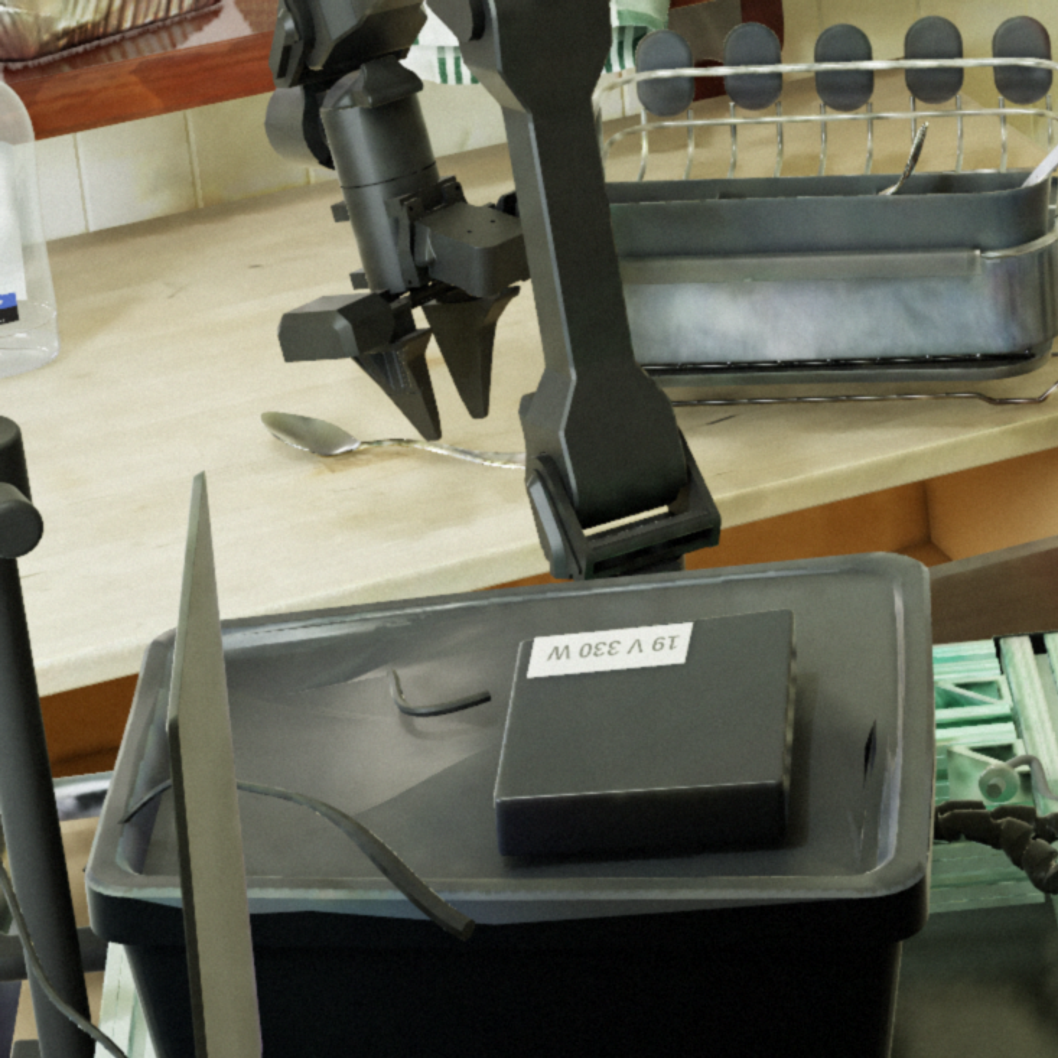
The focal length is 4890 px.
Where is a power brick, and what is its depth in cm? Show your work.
Pixel: (718, 709)
Opposite edges: (503, 741), (793, 723)
Span in the image = √((793 - 503)² + (741 - 723)²) = 291 px
Physical span ≈ 12.8 cm
Depth = focal length × physical span / span in the image = 4890 × 12.8 / 291 = 215.1 cm
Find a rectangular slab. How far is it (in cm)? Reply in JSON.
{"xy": [207, 722], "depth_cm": 191.2}
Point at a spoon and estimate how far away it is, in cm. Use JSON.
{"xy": [316, 439], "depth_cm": 302.8}
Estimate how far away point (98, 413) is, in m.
3.112
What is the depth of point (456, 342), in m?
2.865
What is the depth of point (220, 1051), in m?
1.842
